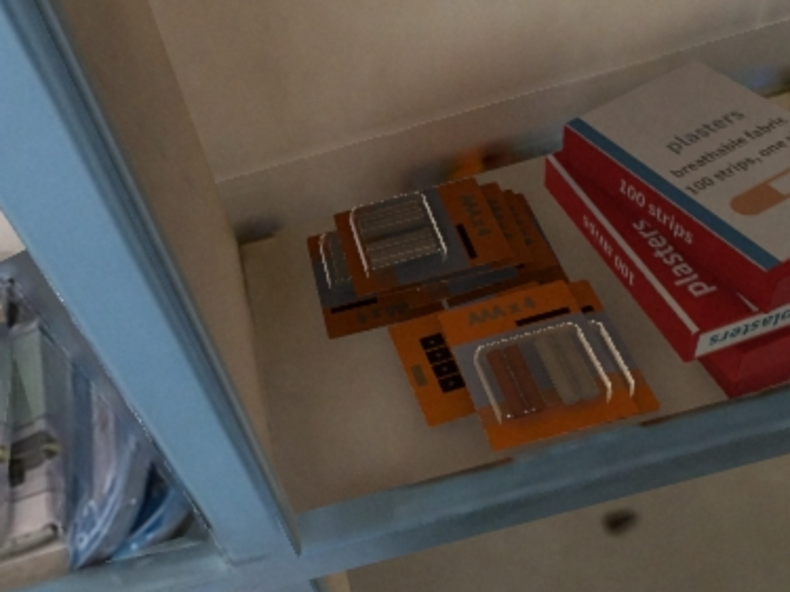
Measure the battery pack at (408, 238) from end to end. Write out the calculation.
Actual size ≈ 10.2 cm
Edges: (345, 255), (492, 216)
Apparent size = √((492 − 345)² + (255 − 216)²) = 152 px
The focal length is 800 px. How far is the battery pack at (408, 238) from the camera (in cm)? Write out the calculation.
Distance from the camera = focal length × actual size ÷ apparent size = 800 × 10.2 ÷ 152 = 53.7 cm
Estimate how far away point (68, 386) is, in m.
0.498
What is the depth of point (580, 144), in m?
0.483
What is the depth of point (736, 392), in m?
0.454
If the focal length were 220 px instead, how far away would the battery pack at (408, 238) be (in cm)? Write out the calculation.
Distance from the camera = focal length × actual size ÷ apparent size = 220 × 10.2 ÷ 152 = 14.8 cm
